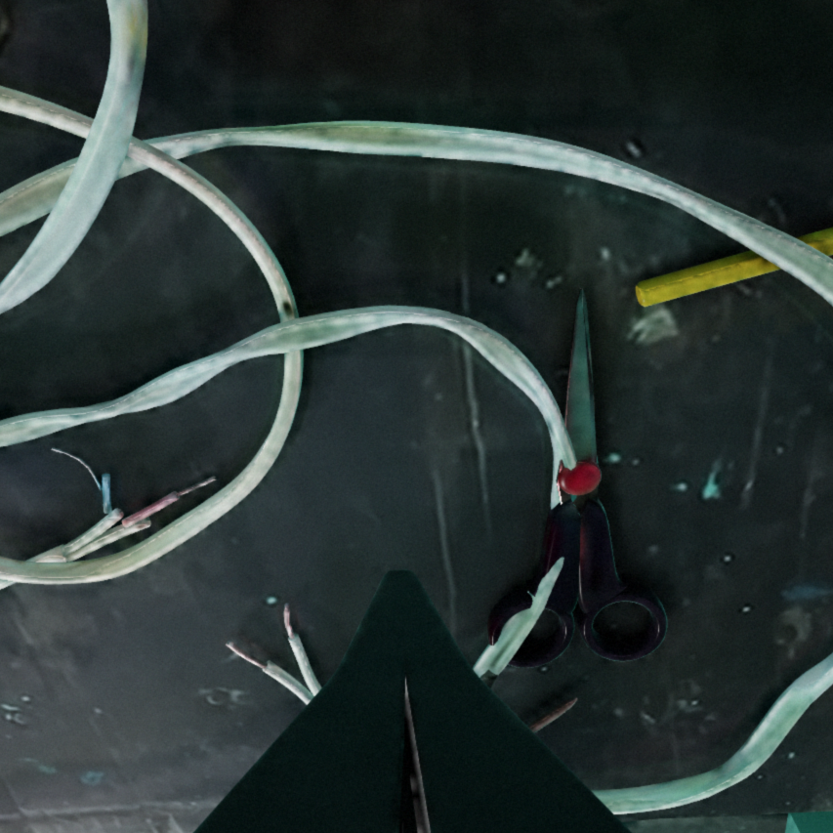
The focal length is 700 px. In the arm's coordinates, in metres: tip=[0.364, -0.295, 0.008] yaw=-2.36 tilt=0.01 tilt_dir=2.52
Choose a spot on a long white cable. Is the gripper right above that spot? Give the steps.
Long white cable: at (318, 326)
Spot straight below the gripper: (394, 360)
Offset right in the picture ≈ -0.019 m
Offset up in the picture ≈ 0.015 m
Picture right, in the arm's axes = (cos(yaw), sin(yaw)) = (cos(-2.36), sin(-2.36)) = (-0.710, -0.704)
Picture up, in the arm's axes = (-sin(yaw), cos(yaw)) = (0.704, -0.710)
Move = offset right · picture right + offset up · picture up = -0.019 · (-0.710, -0.704) + 0.015 · (0.704, -0.710) = (0.024, 0.003) m
Goal = tip + move = (0.364, -0.295) + (0.024, 0.003) = (0.388, -0.292) m
Length of the move = √(0.024² + 0.003²) = 0.024 m
Lined up (within 0.02 m)? 0.024 ≥ 0.02, so no
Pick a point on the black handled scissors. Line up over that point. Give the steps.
Black handled scissors: at (590, 535)
Spot straight below the gripper: (394, 360)
Offset right in the picture ≈ 0.060 m
Offset up in the picture ≈ -0.054 m
Picture right, in the arm's axes = (cos(yaw), sin(yaw)) = (cos(-2.36), sin(-2.36)) = (-0.710, -0.704)
Picture up, in the arm's axes = (-sin(yaw), cos(yaw)) = (0.704, -0.710)
Move = offset right · picture right + offset up · picture up = 0.060 · (-0.710, -0.704) + (-0.054) · (0.704, -0.710) = (-0.081, -0.004) m
Goal = tip + move = (0.364, -0.295) + (-0.081, -0.004) = (0.283, -0.299) m
Length of the move = √((-0.081)² + (-0.004)²) = 0.081 m
Lined up before moving (within 0.02 m)? 0.081 ≥ 0.02, so no
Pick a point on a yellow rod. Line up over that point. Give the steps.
Yellow rod: at (682, 284)
Spot straight below the gripper: (394, 360)
Offset right in the picture ≈ 0.073 m
Offset up in the picture ≈ 0.024 m
Picture right, in the arm's axes = (cos(yaw), sin(yaw)) = (cos(-2.36), sin(-2.36)) = (-0.710, -0.704)
Picture up, in the arm's axes = (-sin(yaw), cos(yaw)) = (0.704, -0.710)
Move = offset right · picture right + offset up · picture up = 0.073 · (-0.710, -0.704) + 0.024 · (0.704, -0.710) = (-0.035, -0.068) m
Goal = tip + move = (0.364, -0.295) + (-0.035, -0.068) = (0.329, -0.363) m
Length of the move = √((-0.035)² + (-0.068)²) = 0.076 m
Lined up before moving (within 0.02 m)? 0.076 ≥ 0.02, so no
